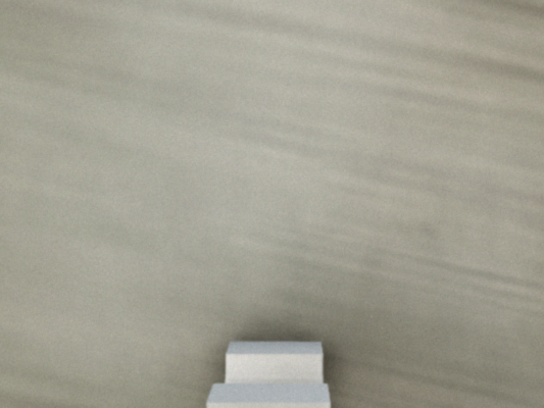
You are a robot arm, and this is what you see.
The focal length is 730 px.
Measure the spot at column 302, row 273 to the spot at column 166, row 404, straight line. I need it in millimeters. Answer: 62
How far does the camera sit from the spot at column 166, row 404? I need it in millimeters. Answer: 237
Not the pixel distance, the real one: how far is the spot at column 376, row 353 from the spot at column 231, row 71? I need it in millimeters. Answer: 101
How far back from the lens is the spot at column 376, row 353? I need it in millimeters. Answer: 234
